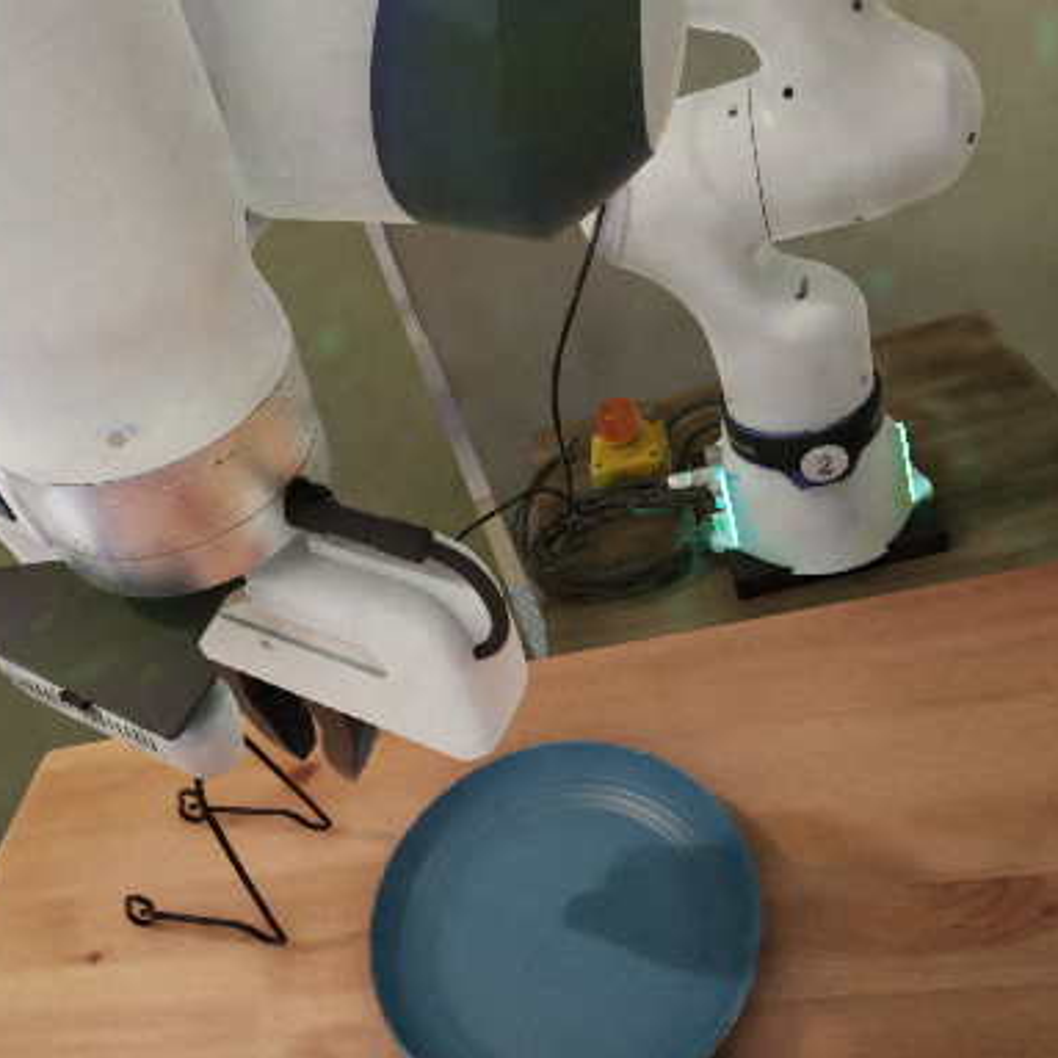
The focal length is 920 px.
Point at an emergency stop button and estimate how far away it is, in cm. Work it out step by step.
Pixel: (620, 451)
Edge pixels: (620, 398), (633, 480)
Apparent span = sqrt((633 - 620)^2 + (480 - 398)^2) = 83 px
Actual span: about 8.3 cm
Distance from the camera = focal length * actual span / apparent span = 920 * 8.3 / 83 = 92.0 cm
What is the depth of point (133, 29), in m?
0.17
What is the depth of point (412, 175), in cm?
22.2
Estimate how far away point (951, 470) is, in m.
0.82
